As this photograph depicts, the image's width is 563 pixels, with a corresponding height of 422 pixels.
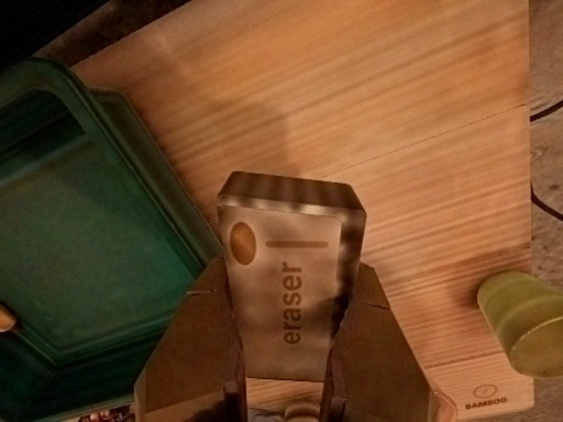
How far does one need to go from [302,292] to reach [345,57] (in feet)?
0.55

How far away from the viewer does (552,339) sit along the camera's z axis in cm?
25.2

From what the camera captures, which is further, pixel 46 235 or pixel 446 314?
pixel 446 314

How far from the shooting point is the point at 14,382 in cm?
31.1

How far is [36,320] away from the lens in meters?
0.32

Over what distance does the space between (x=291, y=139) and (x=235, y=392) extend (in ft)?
0.59

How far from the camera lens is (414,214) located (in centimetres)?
24.7

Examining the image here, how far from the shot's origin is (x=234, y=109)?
21.1 centimetres

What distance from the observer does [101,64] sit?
0.20 m

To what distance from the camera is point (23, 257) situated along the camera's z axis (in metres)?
0.28

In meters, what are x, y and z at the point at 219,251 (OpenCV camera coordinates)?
(-0.058, 0.037, 0.249)

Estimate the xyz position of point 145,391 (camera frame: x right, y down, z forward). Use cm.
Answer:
(-3.9, 5.2, 7.6)

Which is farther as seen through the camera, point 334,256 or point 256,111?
point 256,111

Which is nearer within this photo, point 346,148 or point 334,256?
point 334,256

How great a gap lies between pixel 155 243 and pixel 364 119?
0.733 feet

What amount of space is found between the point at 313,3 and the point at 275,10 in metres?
0.03

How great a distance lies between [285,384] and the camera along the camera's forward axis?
365 mm
